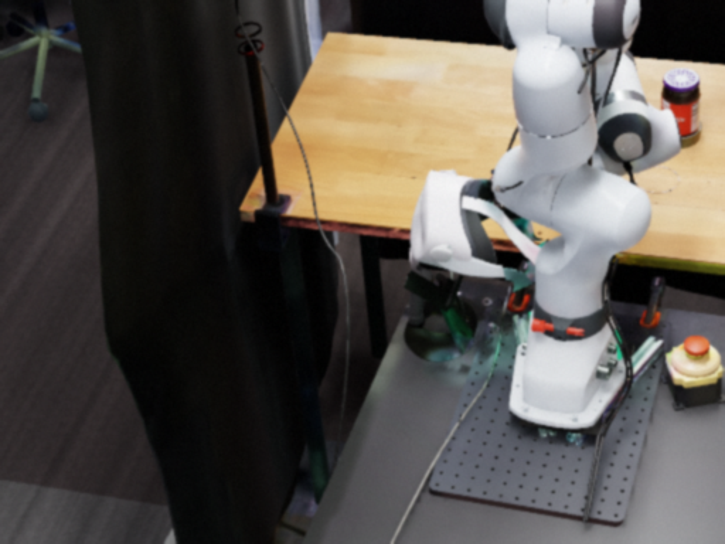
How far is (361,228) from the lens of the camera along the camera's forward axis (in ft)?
10.83

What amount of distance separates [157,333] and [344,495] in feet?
2.12

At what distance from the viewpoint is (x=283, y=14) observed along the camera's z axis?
3625 millimetres

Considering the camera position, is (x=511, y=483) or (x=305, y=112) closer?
(x=511, y=483)

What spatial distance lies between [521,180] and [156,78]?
72.0 cm

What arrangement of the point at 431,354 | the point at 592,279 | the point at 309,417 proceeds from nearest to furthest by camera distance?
the point at 592,279, the point at 431,354, the point at 309,417

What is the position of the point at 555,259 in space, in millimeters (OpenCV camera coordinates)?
(293, -18, 2753)

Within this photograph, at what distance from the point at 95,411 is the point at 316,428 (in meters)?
0.68

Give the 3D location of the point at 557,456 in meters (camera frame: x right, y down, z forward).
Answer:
(0.303, 0.287, 2.821)

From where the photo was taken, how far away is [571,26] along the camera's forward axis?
2475 millimetres

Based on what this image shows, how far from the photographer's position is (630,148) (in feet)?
9.37

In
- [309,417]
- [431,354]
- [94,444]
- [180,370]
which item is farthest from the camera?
[94,444]

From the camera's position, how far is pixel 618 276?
428.7 cm

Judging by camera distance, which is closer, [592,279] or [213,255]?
[592,279]

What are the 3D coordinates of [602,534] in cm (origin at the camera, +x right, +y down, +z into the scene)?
(35.9, 39.3, 271.2)

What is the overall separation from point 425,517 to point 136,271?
76.6 centimetres

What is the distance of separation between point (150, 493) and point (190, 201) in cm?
96.4

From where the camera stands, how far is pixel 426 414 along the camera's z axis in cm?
293.2

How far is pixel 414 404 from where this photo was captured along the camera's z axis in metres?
2.95

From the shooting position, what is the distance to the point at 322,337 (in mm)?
4165

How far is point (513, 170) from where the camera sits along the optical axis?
8.833 feet

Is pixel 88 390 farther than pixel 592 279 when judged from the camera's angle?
Yes

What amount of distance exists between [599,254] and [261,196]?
0.88 meters
